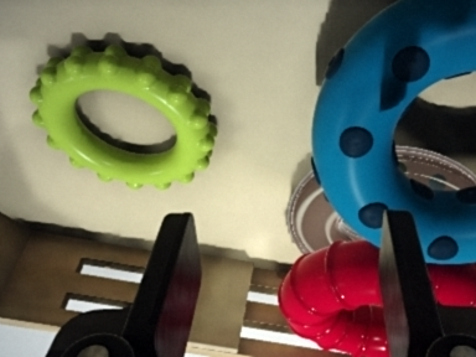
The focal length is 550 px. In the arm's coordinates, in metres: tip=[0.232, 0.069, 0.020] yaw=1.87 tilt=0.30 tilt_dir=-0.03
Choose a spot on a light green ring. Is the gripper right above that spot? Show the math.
Light green ring: pixel (63, 135)
Where the gripper would land: (316, 48)
Error right in the image ≈ -0.094 m
Error up in the image ≈ -0.038 m
Image right, in the arm's axes = (cos(yaw), sin(yaw)) = (cos(1.87), sin(1.87)) = (-0.295, 0.956)
Image up, in the arm's axes = (-sin(yaw), cos(yaw)) = (-0.956, -0.295)
Move = error right × image right + error up × image up = -0.094 × (-0.295, 0.956) + (-0.038) × (-0.956, -0.295) = (0.064, -0.079) m
Target = tip + move = (0.232, 0.069) + (0.064, -0.079) = (0.296, -0.010) m
Length of the move = √(0.064² + (-0.079)²) = 0.102 m
Lined up (within 0.02 m)? 0.102 ≥ 0.02, so no
